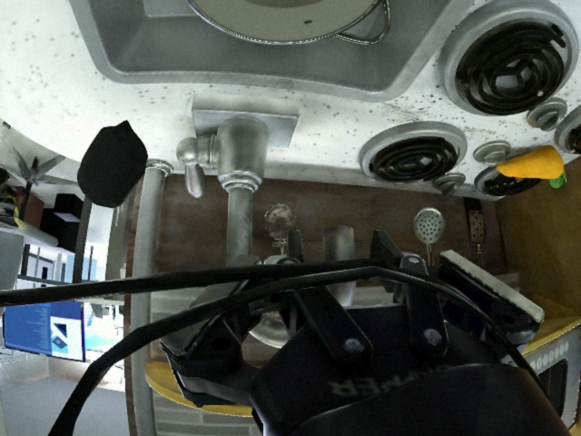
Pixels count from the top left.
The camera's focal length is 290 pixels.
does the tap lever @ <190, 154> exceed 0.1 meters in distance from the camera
Yes
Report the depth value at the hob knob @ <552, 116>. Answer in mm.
195 millimeters
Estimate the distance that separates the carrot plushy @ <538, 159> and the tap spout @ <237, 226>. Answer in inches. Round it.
14 inches
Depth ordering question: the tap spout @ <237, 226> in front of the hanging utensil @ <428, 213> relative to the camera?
Yes
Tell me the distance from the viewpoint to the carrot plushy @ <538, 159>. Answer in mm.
256 millimeters
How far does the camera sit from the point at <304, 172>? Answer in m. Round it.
0.37 meters
